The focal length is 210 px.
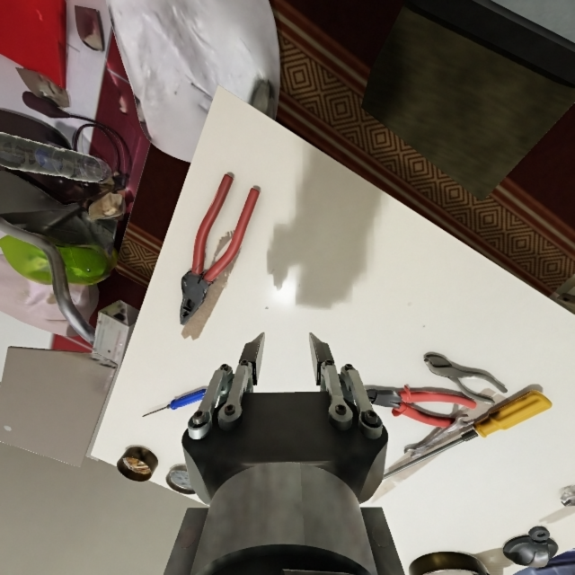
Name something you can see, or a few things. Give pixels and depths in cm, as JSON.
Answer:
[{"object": "red handled combination pliers", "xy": [192, 296], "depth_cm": 26.3}, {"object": "slip joint pliers", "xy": [448, 369], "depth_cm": 27.1}, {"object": "red handled side cutters", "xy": [387, 396], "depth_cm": 29.0}, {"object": "yellow screwdriver", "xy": [490, 425], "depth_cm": 28.9}, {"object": "blue handled screwdriver", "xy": [174, 404], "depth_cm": 32.7}, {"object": "large open spanner", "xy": [457, 423], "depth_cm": 28.9}]

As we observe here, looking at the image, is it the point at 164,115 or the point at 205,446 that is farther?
the point at 164,115

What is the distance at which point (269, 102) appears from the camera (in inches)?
14.37

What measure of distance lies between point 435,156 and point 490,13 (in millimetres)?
184

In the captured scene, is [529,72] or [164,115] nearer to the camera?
[164,115]

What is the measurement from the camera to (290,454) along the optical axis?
0.086 meters

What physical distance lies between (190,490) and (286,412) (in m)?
0.489

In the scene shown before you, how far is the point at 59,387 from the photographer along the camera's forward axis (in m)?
0.384

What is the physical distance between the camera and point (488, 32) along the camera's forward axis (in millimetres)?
329

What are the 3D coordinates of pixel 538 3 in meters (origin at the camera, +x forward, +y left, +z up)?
(0.278, -0.331, 0.375)

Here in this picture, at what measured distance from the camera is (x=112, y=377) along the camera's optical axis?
369 millimetres

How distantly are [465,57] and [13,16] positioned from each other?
3.010 feet

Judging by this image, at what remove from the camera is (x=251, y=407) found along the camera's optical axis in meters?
0.109

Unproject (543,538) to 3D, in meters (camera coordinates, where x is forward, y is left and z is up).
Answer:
(0.371, -0.450, -0.443)

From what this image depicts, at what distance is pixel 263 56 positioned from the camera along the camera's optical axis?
0.336 metres

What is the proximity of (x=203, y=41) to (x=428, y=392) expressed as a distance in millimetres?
598

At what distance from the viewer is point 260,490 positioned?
6.1 centimetres

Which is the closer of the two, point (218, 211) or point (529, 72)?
point (218, 211)
